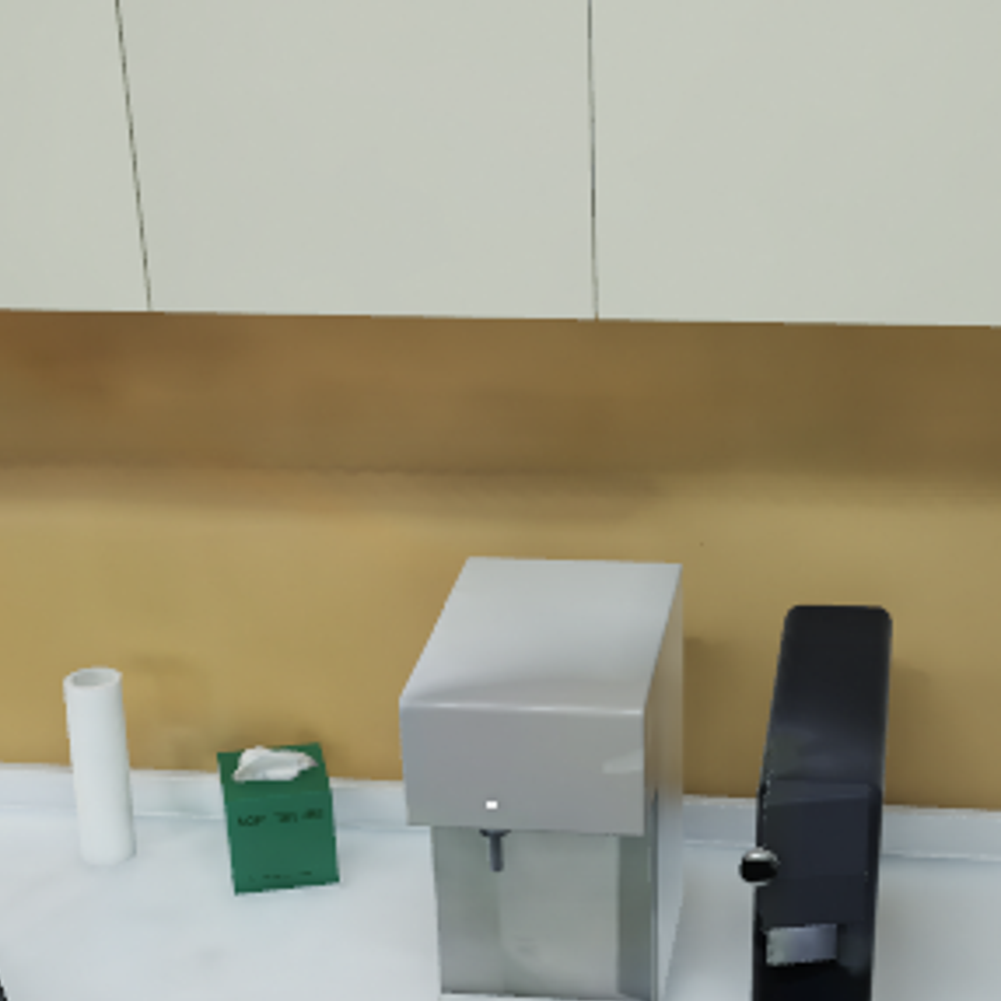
depth to the black coffee machine ... 6 ft.
estimated depth of the white paper roll ... 8 ft.
the black coffee machine at (845,754)–the green tissue box at (264,803) distance ... 2 ft.
the green tissue box z-depth ... 8 ft.
